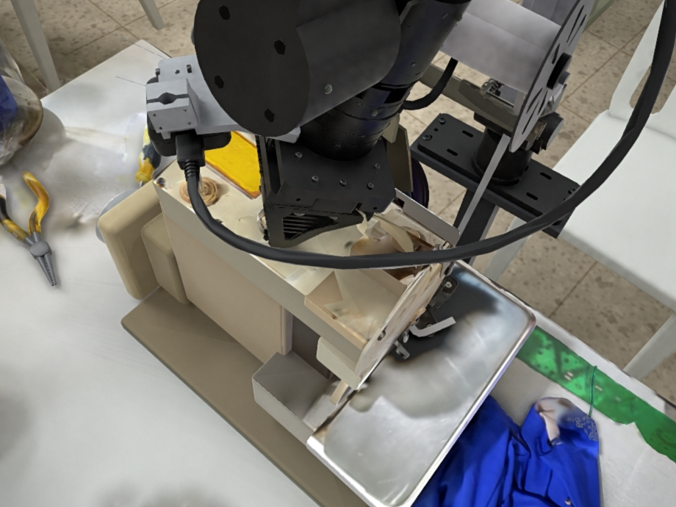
- the spot at pixel (367, 355) → the yellow handled pliers at (37, 249) length: 42.6 cm
- the yellow handled pliers at (37, 249) depth from viewpoint: 65.0 cm
- depth to the spot at pixel (552, 179): 74.8 cm
- the spot at pixel (322, 60) observed depth: 21.3 cm
- further back: the spot at pixel (170, 100) or the spot at pixel (235, 96): The spot at pixel (170, 100)
- distance camera to the spot at pixel (367, 355): 39.0 cm
- the spot at pixel (237, 197) depth: 43.9 cm
- depth of the spot at pixel (536, 112): 34.4 cm
